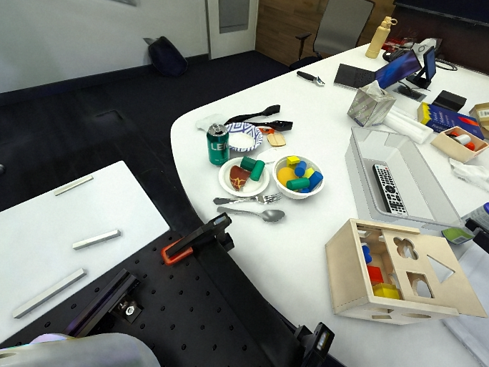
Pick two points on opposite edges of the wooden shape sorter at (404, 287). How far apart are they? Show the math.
True span: about 18.3 cm
Edges: (399, 324), (414, 228)
Span in the image = sqrt((414 - 399)^2 + (324 - 228)^2) = 97 px
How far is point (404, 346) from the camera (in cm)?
38.0
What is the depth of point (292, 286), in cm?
42.8
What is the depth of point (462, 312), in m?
0.31
